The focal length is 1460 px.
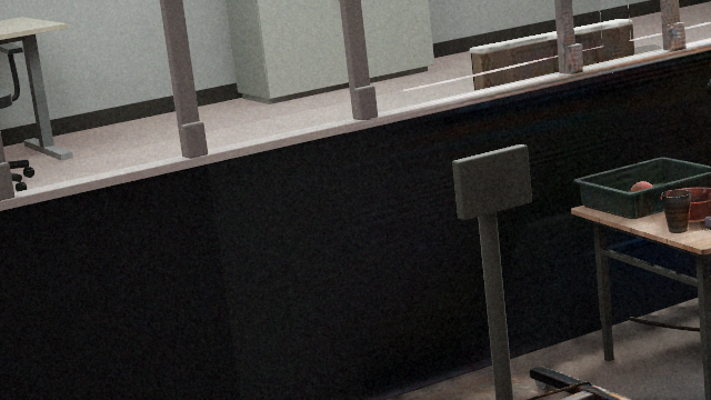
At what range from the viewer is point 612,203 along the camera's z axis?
3.94 m

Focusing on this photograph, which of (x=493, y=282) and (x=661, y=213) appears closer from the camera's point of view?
(x=493, y=282)

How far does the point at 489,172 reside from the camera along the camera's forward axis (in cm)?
340.9

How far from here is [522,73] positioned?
447.1cm

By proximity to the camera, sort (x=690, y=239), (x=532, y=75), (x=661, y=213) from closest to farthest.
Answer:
1. (x=690, y=239)
2. (x=661, y=213)
3. (x=532, y=75)

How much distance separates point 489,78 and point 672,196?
2.803 ft

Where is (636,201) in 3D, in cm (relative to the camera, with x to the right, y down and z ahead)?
(74.4, 0.4, 387.4)

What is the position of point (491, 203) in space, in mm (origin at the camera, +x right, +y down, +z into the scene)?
(319, 9, 3426)

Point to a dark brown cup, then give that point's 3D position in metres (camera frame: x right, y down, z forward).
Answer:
[676, 198], at (0.807, -0.004, 3.681)

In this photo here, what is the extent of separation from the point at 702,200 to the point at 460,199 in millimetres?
829

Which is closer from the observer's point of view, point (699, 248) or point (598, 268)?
point (699, 248)

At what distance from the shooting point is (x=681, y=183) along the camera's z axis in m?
3.94

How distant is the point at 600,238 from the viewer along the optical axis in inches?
159.41

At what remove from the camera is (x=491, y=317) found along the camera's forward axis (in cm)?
353.1

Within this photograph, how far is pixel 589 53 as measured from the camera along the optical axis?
15.056 feet

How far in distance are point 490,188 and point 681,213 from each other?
583 millimetres

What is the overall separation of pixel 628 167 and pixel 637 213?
0.950ft

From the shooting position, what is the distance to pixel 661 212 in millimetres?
3924
